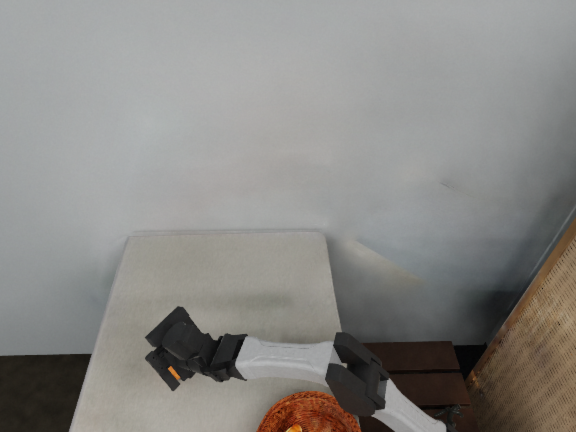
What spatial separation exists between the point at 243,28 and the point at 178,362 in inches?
28.94

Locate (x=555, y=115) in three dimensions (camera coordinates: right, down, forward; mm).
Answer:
(717, -269, 1148)

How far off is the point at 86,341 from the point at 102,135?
1.115 metres

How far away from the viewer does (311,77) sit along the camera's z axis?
106.4 cm

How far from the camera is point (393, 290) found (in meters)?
1.701

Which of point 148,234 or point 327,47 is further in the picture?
point 148,234

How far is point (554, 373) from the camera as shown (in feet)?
3.286

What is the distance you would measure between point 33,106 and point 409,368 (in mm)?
1294

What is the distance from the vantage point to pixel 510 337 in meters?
1.195

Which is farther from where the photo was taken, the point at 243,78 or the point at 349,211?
the point at 349,211

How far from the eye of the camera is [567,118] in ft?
3.791

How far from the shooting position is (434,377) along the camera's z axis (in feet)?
4.467

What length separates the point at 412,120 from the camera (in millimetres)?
1154

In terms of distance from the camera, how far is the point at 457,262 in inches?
62.42

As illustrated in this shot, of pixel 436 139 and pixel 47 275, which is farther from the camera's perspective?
pixel 47 275

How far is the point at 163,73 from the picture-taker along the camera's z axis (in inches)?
41.47

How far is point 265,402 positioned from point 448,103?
87.4cm

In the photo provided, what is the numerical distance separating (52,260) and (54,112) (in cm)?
61.6

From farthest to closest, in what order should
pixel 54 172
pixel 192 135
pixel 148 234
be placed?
1. pixel 148 234
2. pixel 54 172
3. pixel 192 135

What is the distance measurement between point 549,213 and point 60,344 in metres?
1.986

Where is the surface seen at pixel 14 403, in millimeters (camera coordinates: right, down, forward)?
(-1110, 762, 1831)

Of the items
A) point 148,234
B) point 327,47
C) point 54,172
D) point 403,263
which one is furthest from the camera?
point 403,263

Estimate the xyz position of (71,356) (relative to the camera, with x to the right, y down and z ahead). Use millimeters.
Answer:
(-953, 620, 1977)
